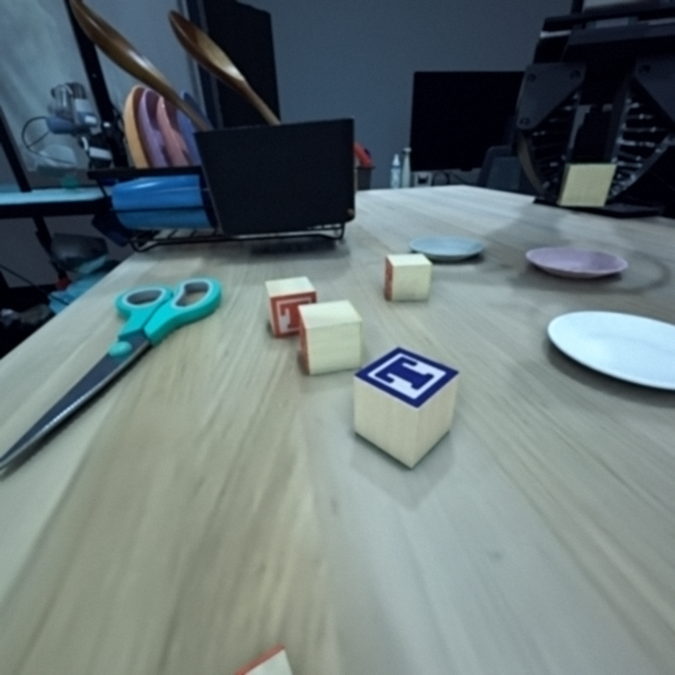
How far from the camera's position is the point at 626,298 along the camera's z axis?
0.865 ft

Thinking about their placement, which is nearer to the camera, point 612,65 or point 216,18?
point 612,65

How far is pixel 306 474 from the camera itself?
0.428 feet

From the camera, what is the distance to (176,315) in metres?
0.241

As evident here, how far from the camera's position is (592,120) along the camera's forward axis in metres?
0.525

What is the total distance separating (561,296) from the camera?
10.67 inches

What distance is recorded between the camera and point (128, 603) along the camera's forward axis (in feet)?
0.311

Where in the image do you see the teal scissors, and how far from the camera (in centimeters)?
(136, 331), 22.4 centimeters

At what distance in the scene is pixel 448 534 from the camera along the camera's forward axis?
0.357 feet

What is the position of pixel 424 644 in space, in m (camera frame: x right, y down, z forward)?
(0.021, 0.075, 0.085)

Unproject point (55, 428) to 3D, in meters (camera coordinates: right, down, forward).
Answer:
(-0.128, 0.041, 0.157)

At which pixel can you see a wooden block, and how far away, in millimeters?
(577, 179), 263 millimeters

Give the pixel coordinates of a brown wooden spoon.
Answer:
(132, 61)

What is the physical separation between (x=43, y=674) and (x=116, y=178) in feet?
1.334

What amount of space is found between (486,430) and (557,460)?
27 millimetres

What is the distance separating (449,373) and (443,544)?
5.7cm

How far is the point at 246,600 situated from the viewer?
0.095 m

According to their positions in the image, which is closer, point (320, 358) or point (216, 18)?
point (320, 358)

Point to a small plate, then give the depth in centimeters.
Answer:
[591,346], 19.7 centimeters

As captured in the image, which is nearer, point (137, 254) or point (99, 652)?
point (99, 652)

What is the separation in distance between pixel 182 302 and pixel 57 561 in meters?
0.198

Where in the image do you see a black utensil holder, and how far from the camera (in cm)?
(251,167), 32.8 cm
